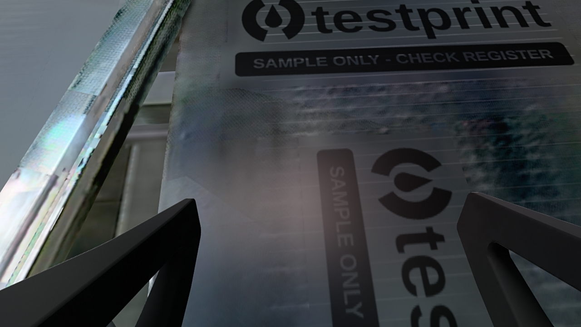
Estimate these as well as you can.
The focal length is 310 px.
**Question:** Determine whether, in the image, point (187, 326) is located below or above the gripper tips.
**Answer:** below

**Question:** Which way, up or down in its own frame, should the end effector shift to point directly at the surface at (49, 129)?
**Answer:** down

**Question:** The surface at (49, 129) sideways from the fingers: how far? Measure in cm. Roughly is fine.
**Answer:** left: 16

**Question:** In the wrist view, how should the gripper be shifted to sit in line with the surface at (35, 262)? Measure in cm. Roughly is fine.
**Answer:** left: 15, down: 7

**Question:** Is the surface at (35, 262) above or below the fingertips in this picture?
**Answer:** below

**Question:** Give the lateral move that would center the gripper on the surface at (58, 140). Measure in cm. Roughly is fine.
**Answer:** left: 16

